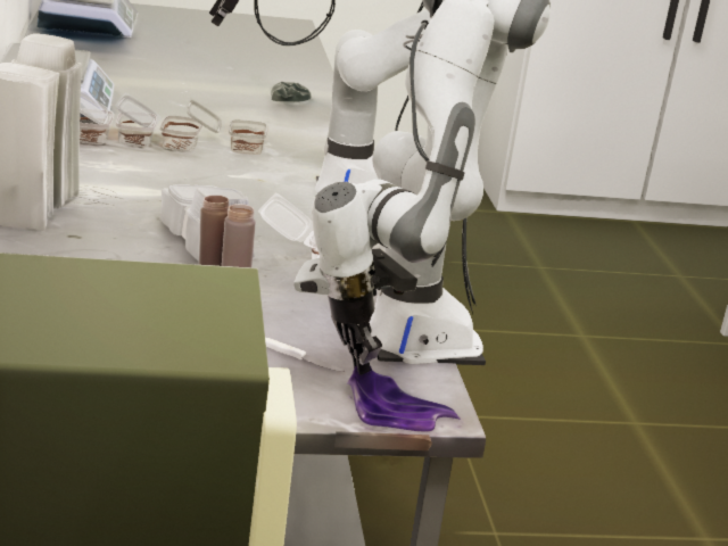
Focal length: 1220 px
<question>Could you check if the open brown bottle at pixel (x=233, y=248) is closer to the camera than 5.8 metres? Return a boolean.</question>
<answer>true</answer>
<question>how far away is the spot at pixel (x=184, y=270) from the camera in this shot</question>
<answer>1.37 metres</answer>
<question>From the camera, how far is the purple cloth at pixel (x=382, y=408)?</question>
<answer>2.06 metres</answer>
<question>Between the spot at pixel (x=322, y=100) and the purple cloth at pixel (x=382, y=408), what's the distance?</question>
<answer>1.83 metres</answer>
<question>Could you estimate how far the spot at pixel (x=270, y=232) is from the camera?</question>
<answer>2.72 metres</answer>
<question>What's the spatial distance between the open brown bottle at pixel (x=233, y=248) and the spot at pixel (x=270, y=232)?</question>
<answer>0.40 metres</answer>
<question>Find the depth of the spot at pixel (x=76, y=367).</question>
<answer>1.14 metres</answer>
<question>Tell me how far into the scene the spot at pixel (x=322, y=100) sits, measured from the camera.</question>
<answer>3.72 metres</answer>
